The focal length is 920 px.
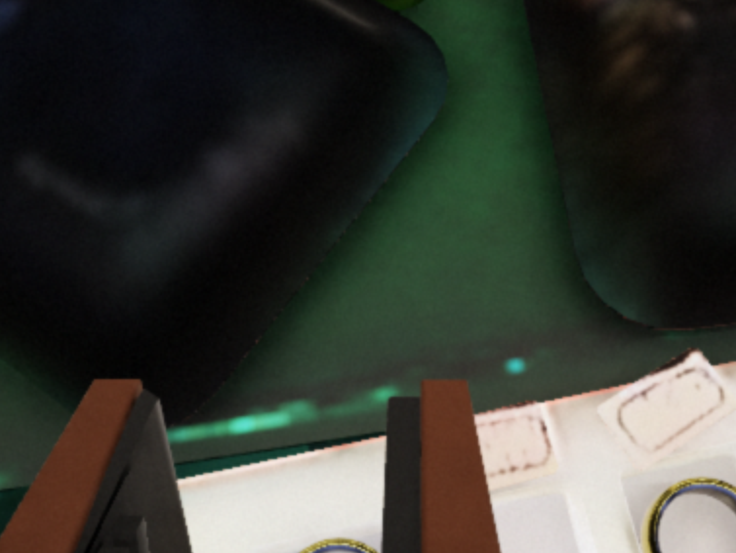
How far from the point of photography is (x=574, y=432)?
0.176 metres

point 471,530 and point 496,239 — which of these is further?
point 496,239

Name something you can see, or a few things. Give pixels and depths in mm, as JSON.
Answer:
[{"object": "gold ring", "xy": [731, 497], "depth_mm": 175}]

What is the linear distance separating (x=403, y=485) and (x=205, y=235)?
0.125 m

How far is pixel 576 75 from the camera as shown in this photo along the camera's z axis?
0.214 metres

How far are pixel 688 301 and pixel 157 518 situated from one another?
141 mm

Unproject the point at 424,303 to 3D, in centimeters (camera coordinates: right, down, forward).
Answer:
(1.3, 0.6, 20.9)

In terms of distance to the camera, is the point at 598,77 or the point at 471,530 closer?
the point at 471,530

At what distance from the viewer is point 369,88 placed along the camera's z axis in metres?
0.208

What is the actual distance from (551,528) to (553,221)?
7.2cm

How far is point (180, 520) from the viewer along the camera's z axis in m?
0.091

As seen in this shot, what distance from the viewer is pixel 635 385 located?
0.179 metres

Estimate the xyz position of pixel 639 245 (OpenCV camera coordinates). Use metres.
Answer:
(0.058, -0.007, 0.194)

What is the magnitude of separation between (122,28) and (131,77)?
13 millimetres

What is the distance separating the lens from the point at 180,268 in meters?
0.189

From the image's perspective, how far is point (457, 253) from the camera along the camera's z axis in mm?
214

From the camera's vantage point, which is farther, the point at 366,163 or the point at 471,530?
the point at 366,163

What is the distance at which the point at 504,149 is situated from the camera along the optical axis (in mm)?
223
